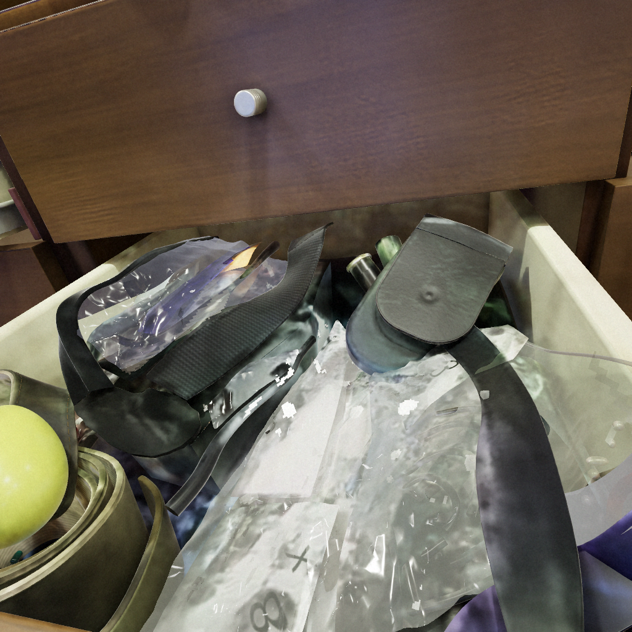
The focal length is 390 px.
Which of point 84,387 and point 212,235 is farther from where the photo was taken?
point 212,235

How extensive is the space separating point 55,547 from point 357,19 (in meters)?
0.237

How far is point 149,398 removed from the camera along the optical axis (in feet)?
0.590

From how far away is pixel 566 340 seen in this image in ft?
0.536

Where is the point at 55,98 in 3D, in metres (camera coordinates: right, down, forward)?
(-0.152, -0.127, 0.230)

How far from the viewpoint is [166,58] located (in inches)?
8.15

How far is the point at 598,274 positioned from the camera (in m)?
0.219

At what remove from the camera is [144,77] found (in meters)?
0.214

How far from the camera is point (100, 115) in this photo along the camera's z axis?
23.0 cm

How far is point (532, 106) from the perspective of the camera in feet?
0.607

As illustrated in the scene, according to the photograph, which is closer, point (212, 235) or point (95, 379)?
point (95, 379)

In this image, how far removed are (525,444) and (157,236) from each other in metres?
0.317

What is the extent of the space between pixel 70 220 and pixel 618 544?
1.048 ft

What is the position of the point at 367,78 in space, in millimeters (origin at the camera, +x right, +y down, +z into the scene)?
(25, -116, 193)

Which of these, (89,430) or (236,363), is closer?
(236,363)

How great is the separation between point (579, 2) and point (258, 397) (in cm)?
22.0

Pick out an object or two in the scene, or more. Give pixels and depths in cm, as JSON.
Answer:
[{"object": "grey black pouch", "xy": [451, 268], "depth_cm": 20.5}]

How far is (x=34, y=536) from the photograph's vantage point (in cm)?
19.1
